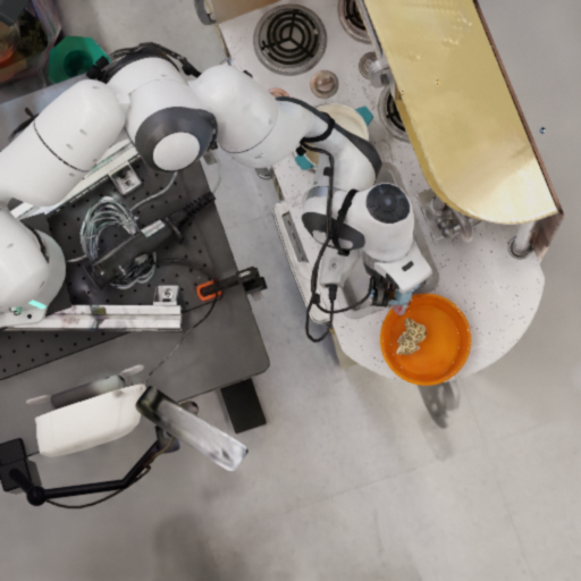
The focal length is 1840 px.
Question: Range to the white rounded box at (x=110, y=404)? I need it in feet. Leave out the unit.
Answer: 9.7

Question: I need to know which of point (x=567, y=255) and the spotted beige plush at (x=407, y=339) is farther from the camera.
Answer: point (x=567, y=255)

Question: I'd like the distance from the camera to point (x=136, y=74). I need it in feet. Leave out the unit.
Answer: 8.8

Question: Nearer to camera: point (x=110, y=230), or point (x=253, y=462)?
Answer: point (x=110, y=230)

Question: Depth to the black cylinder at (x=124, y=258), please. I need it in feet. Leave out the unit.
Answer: 10.1

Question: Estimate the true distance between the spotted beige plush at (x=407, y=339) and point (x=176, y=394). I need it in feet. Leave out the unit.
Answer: 1.4

